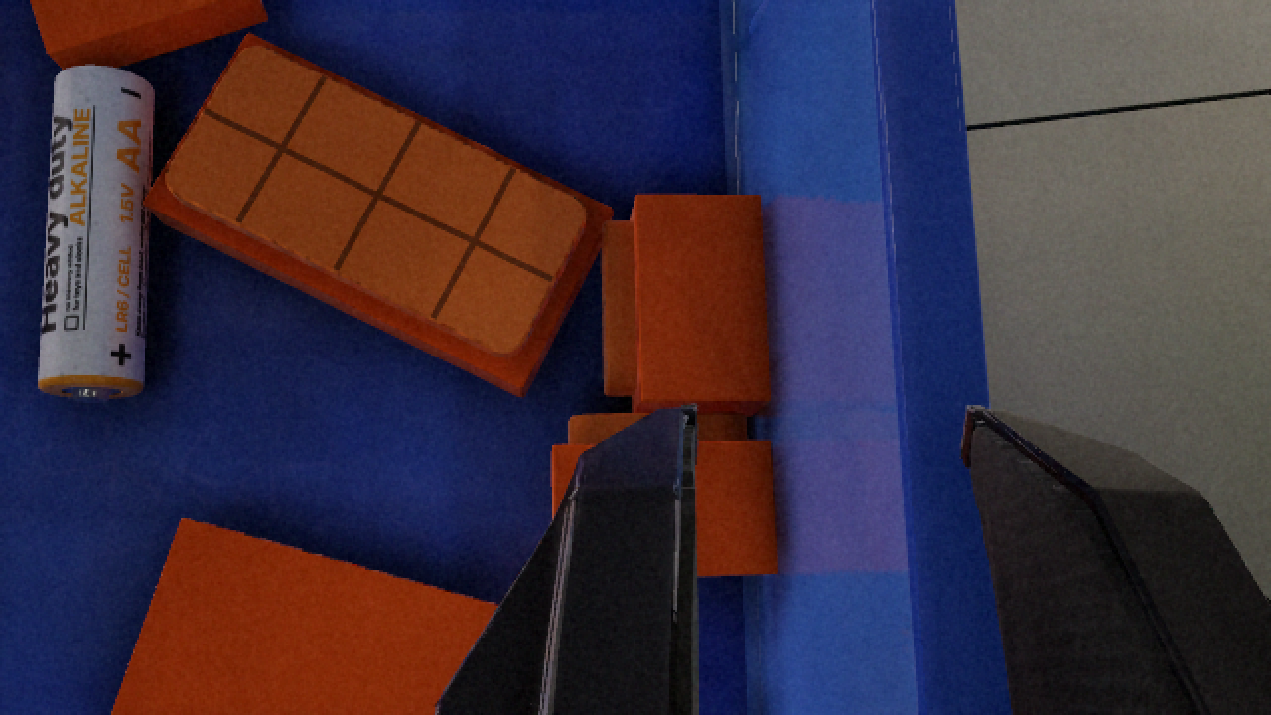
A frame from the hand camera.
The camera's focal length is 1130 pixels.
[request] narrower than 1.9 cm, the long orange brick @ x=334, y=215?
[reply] no
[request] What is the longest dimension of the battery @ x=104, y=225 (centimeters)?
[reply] Based on the photo, the length of the battery @ x=104, y=225 is estimated at 5.1 cm.
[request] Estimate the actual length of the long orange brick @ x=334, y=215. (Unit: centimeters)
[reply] From one end to the other, the long orange brick @ x=334, y=215 is roughly 6.3 cm.
